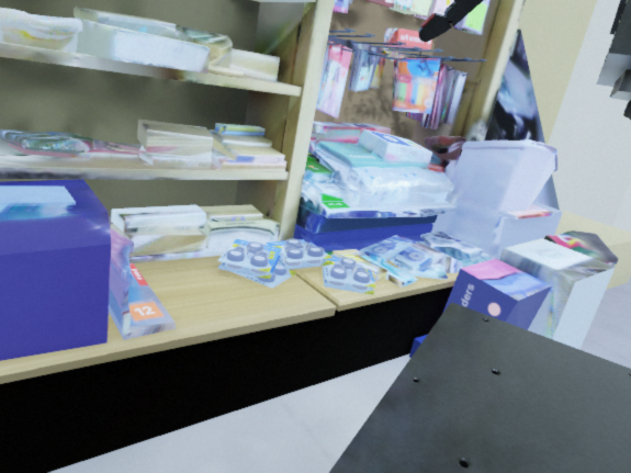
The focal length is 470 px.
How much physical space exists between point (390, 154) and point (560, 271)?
0.593 m

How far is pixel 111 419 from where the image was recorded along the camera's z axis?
847 millimetres

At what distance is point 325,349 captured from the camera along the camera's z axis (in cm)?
114.8

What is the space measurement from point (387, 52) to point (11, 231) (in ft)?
4.310

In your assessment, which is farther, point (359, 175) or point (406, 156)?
point (406, 156)

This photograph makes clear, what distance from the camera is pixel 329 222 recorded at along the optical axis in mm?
1337

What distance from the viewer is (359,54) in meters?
1.457

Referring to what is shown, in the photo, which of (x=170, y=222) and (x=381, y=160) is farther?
(x=381, y=160)

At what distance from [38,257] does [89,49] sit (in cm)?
47.2

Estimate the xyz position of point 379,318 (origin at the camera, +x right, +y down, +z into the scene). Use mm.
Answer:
(167, 216, 1235)

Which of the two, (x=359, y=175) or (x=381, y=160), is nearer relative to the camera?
(x=359, y=175)

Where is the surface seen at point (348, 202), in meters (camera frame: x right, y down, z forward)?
(0.097, -0.101, 1.387)

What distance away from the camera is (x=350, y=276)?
119.6cm

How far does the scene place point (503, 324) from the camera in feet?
2.419

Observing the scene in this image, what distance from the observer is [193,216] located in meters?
1.201

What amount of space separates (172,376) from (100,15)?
73.0 centimetres

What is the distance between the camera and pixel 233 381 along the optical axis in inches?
39.31

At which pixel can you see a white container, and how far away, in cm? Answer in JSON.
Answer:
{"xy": [43, 33], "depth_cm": 85.4}
